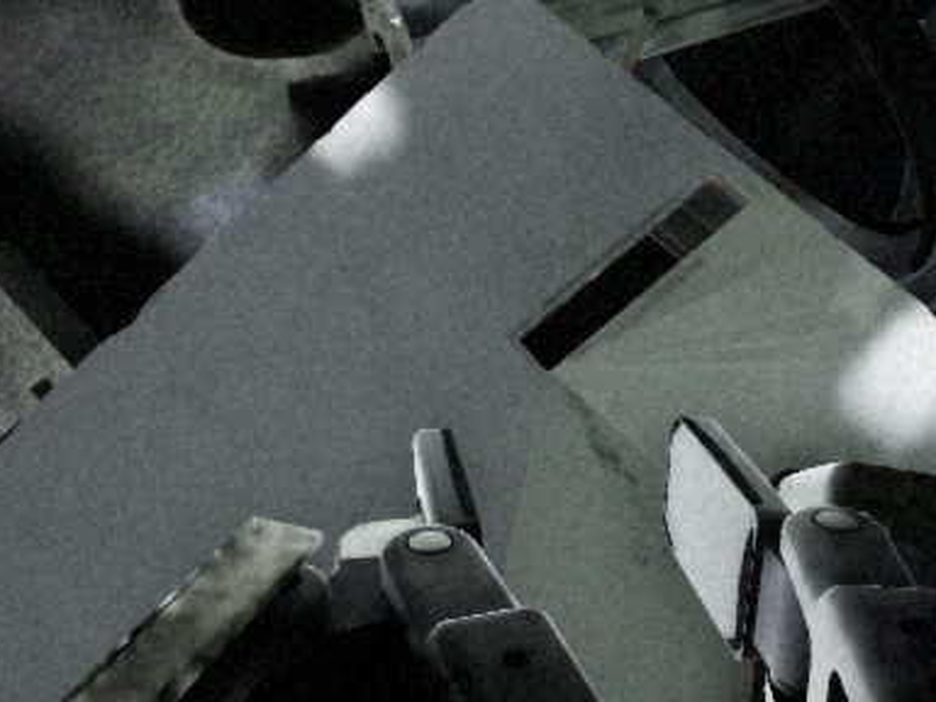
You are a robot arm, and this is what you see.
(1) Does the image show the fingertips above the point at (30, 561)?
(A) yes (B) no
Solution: A
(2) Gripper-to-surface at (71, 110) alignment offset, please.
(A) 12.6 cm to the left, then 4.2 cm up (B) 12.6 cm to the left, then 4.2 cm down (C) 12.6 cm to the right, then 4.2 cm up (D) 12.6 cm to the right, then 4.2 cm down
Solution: A
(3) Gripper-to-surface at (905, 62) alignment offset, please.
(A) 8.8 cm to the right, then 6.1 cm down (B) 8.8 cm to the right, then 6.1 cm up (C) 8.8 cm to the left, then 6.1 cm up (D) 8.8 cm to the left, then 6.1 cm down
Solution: B
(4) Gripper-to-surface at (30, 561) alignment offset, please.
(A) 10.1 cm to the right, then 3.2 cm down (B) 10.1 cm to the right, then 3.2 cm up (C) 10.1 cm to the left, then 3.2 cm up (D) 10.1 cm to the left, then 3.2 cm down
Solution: D
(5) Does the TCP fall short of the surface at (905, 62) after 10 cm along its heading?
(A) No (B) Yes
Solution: A
